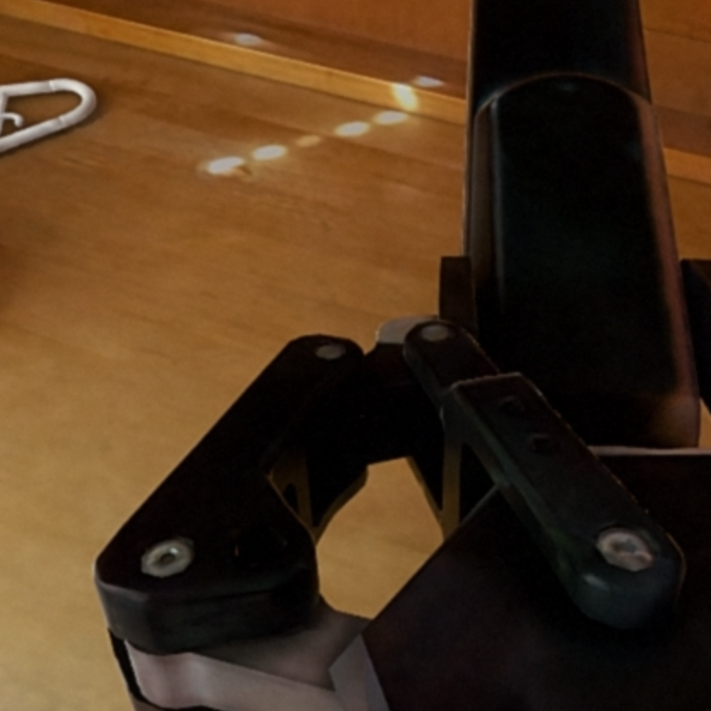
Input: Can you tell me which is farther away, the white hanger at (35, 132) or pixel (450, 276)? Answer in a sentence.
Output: Comparing pixel (450, 276) and the white hanger at (35, 132), the more distant object is the white hanger at (35, 132).
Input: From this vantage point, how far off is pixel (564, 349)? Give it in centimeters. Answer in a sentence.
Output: Measured from the camera, pixel (564, 349) is 13.8 cm away.
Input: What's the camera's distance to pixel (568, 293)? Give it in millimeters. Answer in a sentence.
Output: From the viewpoint of this photo, pixel (568, 293) is 145 mm away.
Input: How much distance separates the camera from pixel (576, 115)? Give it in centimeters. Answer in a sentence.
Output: From where the picture was taken, pixel (576, 115) is about 17.3 cm away.
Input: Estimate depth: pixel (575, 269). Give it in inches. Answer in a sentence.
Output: Measured from the camera, pixel (575, 269) is 5.8 in away.
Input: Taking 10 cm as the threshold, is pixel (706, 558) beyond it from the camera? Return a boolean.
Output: false
